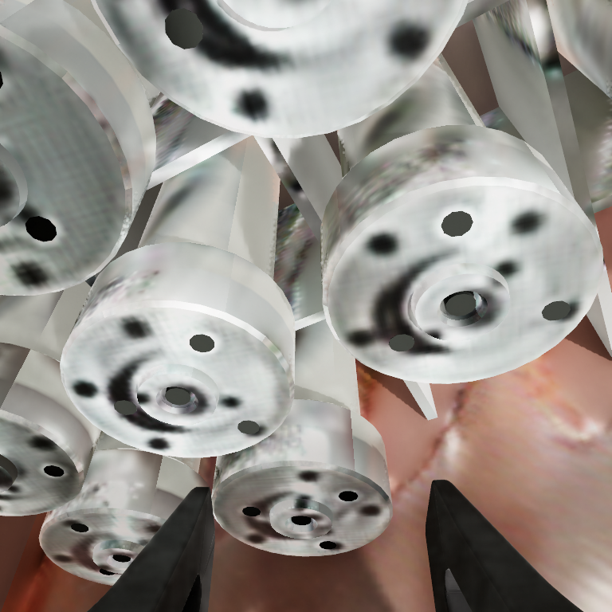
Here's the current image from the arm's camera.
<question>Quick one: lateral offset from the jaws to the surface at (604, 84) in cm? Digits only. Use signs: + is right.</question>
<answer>4.8</answer>
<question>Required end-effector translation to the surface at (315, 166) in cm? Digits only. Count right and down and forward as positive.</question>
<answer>-0.1, -5.4, 4.4</answer>
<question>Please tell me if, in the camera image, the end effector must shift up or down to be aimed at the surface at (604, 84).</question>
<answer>up</answer>
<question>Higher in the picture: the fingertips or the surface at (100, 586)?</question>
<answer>the fingertips</answer>
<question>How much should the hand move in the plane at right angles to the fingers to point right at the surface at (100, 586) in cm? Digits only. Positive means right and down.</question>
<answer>-6.2, 6.2</answer>
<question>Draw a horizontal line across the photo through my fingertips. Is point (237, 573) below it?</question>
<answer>yes</answer>
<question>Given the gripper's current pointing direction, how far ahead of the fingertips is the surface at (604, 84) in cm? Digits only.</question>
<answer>2.6</answer>
